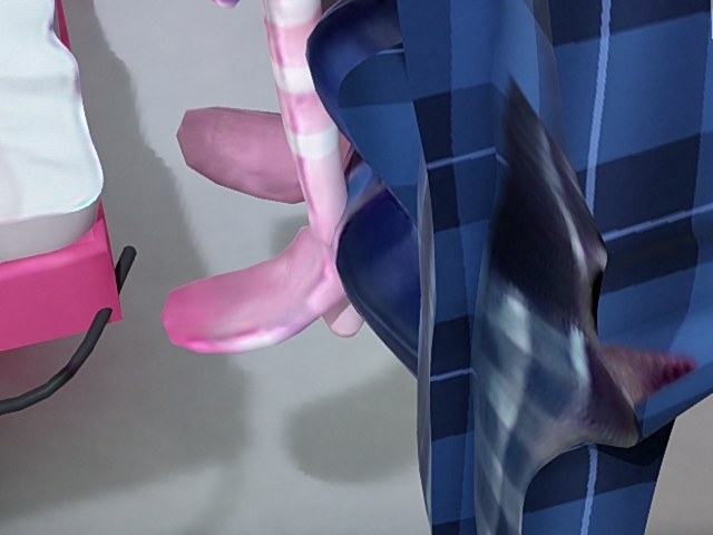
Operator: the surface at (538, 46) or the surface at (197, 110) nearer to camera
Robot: the surface at (538, 46)
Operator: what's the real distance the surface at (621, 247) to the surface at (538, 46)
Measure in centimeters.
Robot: 9.4 cm
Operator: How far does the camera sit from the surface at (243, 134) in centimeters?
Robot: 129.7 cm
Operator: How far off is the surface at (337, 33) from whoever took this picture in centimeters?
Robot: 101.5 cm
